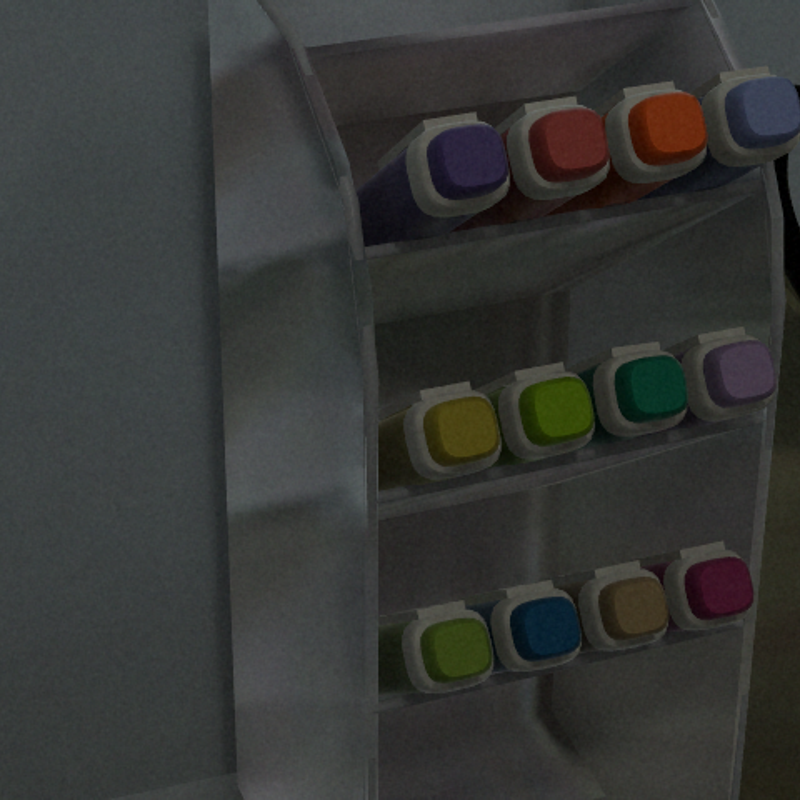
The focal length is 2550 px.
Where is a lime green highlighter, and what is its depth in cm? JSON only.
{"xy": [430, 647], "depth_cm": 44.0}
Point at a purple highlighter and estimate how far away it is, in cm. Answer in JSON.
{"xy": [429, 190], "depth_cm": 39.1}
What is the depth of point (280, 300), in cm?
46.0
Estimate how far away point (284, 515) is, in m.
0.487
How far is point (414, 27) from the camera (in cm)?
48.7
